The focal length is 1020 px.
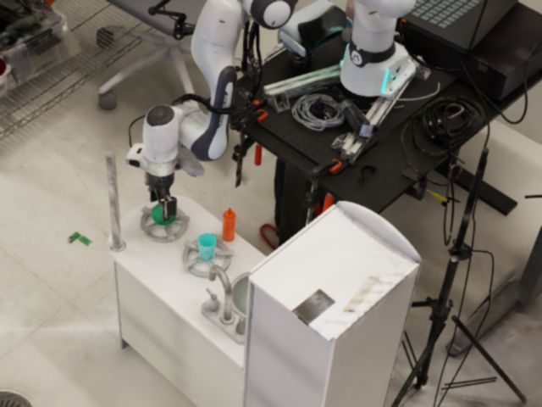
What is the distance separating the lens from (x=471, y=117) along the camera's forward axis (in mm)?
2806

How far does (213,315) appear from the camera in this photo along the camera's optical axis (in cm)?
262.3

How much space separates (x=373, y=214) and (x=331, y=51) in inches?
32.49

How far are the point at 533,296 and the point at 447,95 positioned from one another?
74.9cm

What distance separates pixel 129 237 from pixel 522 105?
169.0 cm

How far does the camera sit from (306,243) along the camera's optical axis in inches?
91.50

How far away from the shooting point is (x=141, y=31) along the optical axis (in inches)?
152.82

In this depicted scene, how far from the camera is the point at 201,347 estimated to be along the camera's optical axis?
2.668m

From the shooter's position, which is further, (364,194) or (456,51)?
(456,51)

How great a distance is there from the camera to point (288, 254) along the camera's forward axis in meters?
2.299

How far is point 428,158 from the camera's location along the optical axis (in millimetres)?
2715

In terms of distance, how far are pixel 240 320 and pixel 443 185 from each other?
635mm

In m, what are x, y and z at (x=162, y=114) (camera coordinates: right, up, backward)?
(-0.270, 0.222, -2.530)

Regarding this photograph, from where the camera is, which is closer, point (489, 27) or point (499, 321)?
point (489, 27)

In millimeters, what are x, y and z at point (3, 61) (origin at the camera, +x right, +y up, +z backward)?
(-919, 488, -3510)

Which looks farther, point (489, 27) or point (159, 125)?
point (489, 27)

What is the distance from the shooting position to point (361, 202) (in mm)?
2592
